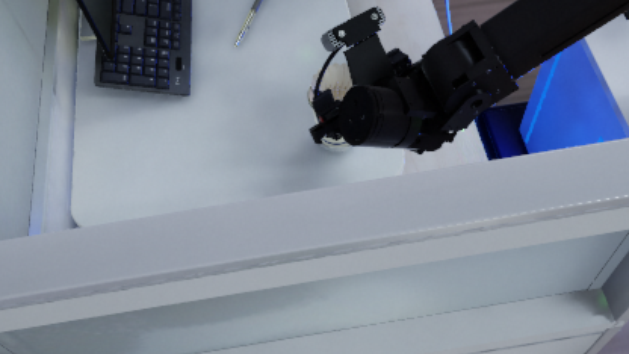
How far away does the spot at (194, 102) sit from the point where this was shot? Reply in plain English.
The spot at (194, 102) sits about 0.990 metres away.
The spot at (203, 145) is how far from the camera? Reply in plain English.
It's roughly 0.947 metres from the lens.
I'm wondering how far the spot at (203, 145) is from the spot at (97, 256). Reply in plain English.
The distance is about 0.513 metres.
